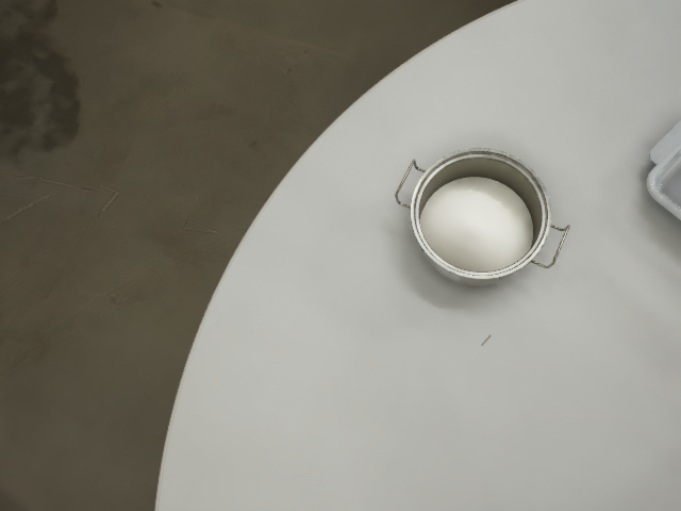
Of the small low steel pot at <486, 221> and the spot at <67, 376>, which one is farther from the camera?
The spot at <67, 376>

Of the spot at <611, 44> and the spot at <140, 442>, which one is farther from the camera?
The spot at <140, 442>

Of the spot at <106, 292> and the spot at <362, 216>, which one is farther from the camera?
The spot at <106, 292>

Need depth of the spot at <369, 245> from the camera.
61.5 cm

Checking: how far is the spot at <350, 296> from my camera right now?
60.3 cm

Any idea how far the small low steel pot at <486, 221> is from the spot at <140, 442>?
87.6 cm

